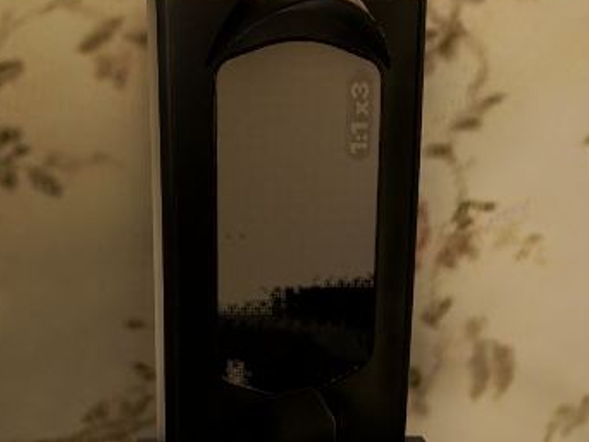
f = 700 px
Seen from the camera, the black rectangular slab at (x=274, y=74) lies at a depth of 14.2 cm.
Looking at pixel (x=312, y=172) and pixel (x=4, y=351), the camera sits closer to pixel (x=312, y=172).
Along the optical axis, pixel (x=541, y=16) is offset behind pixel (x=278, y=212) by 6.1 cm.
The image puts pixel (x=260, y=47) at a depth of 13.9 cm.
Relative to the camera, pixel (x=348, y=135) sits at a depth of 14.9 cm.
The estimated depth of pixel (x=14, y=74) from the camera is 18.5 cm.
